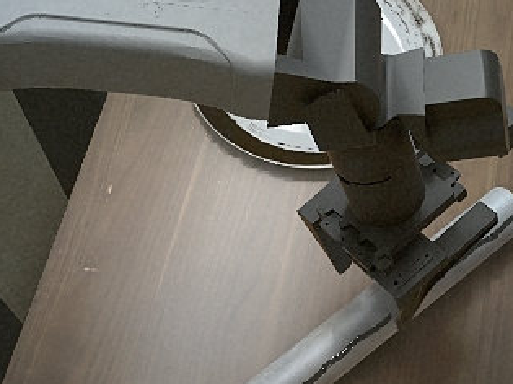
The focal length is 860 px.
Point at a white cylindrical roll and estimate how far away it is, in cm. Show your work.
Pixel: (352, 345)
Edge pixels: (304, 338), (337, 379)
Span in the image = √((337 − 304)² + (379 − 338)²) = 53 px
True span ≈ 4.4 cm
Depth = focal length × true span / span in the image = 860 × 4.4 / 53 = 71.4 cm
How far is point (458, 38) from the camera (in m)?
0.90
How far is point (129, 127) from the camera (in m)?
0.87
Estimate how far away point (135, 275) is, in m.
0.80
